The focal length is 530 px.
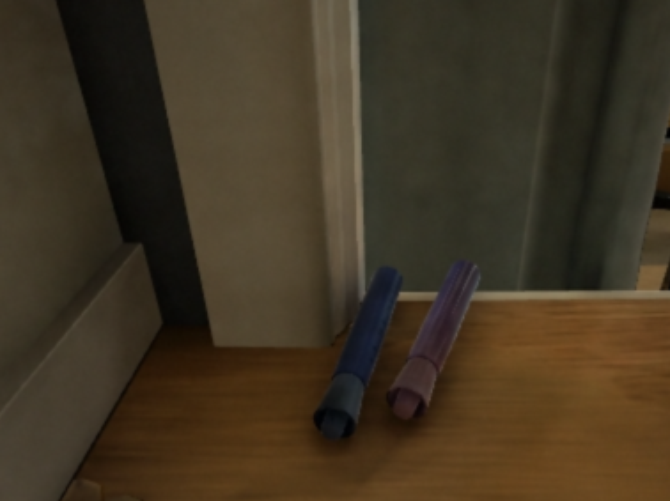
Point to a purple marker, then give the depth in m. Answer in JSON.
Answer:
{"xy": [431, 333], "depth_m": 0.253}

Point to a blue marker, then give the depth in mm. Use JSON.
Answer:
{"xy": [367, 316], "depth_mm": 268}

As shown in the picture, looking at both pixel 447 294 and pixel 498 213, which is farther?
pixel 498 213

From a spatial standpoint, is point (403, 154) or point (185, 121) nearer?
point (185, 121)

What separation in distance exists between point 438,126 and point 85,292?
270 mm

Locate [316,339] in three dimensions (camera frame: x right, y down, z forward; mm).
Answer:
(-9, 46, 275)

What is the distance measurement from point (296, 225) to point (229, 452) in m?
0.101

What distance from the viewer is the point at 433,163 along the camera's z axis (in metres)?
0.410

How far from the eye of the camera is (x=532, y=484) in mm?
197

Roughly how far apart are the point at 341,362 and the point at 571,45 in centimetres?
30.5

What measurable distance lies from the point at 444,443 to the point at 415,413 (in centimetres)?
1.8

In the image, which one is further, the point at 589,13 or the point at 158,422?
the point at 589,13

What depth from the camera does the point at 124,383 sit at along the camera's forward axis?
25.7cm

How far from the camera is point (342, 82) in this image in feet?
0.767

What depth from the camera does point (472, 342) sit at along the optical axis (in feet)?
0.898

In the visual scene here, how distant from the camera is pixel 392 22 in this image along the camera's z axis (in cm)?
35.0

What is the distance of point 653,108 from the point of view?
39.2 cm

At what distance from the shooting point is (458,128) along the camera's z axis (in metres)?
0.401

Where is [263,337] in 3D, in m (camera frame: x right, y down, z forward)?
(-0.037, 0.045, 0.277)
